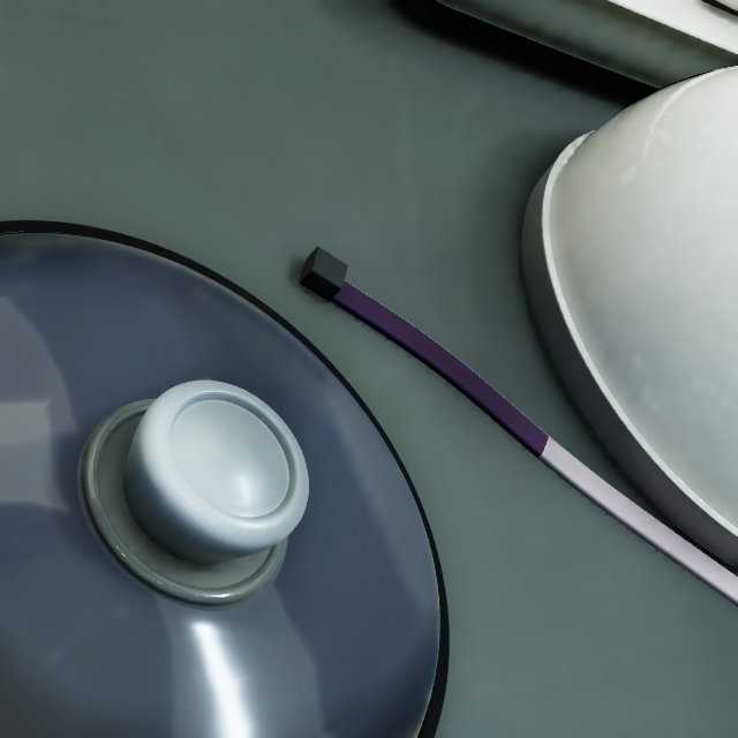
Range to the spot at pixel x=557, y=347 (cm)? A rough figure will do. 32cm
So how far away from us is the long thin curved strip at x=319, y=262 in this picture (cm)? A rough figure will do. 29cm
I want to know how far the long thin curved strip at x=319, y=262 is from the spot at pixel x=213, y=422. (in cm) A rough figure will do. 8cm
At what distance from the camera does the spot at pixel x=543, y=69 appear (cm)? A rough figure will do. 39cm
